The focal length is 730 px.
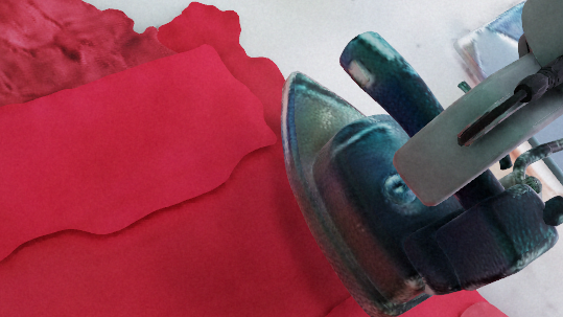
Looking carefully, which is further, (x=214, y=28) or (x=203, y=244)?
(x=214, y=28)

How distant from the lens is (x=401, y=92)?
484mm

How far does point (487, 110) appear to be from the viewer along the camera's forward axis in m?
0.338

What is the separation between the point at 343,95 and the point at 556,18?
334 millimetres

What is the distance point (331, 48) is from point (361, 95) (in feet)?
0.183

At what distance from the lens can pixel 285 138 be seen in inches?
22.25

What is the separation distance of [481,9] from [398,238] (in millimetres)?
464

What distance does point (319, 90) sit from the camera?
1.938 feet

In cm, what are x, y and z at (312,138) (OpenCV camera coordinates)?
(2.4, -1.5, 56.2)

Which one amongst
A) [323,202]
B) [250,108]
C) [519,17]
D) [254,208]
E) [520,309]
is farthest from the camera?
[519,17]

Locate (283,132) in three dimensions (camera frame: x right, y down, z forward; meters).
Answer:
(0.002, -0.020, 0.570)

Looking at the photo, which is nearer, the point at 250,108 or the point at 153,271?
the point at 153,271

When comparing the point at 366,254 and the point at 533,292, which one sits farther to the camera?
the point at 533,292

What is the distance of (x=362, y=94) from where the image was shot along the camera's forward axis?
70.6cm

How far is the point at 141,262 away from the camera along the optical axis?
0.509 meters

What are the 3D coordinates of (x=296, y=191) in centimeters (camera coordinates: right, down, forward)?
(1.1, 2.5, 54.8)

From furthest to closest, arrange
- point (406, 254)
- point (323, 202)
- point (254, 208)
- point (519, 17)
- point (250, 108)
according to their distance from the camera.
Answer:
point (519, 17) > point (250, 108) > point (254, 208) > point (323, 202) > point (406, 254)

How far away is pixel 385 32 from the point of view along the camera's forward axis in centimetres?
76.7

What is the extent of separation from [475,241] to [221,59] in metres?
0.281

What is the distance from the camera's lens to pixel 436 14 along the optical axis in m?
0.826

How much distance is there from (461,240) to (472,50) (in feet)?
1.270

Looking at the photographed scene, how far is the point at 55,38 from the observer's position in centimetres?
55.6

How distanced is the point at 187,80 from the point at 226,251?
14.8 centimetres
